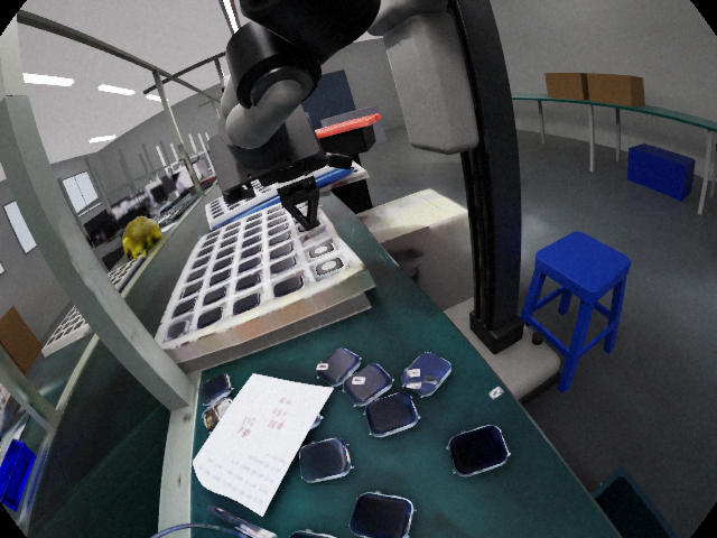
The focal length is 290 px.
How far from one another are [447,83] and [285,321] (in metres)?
0.479

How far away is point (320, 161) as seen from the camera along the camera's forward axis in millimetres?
280

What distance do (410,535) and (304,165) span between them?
334mm

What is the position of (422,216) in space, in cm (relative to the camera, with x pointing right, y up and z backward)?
(26.6, 21.5, -118.5)

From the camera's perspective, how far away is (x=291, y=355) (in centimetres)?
34.6

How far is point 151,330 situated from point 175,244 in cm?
61.2

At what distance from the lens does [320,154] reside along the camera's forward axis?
0.277 metres

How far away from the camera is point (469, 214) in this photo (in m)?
0.721

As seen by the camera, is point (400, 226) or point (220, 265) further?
point (400, 226)

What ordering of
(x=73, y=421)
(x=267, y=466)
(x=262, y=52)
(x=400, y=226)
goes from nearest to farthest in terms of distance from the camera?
(x=262, y=52), (x=267, y=466), (x=73, y=421), (x=400, y=226)

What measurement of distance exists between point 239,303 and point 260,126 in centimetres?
27.2

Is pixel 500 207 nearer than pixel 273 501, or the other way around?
pixel 273 501

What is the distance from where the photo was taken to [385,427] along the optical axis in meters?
0.226

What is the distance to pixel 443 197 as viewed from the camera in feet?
4.278

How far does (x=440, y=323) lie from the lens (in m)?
0.326

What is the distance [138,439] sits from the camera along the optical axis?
0.266 metres

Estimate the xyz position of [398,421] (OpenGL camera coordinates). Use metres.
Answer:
(0.034, -0.131, -0.227)
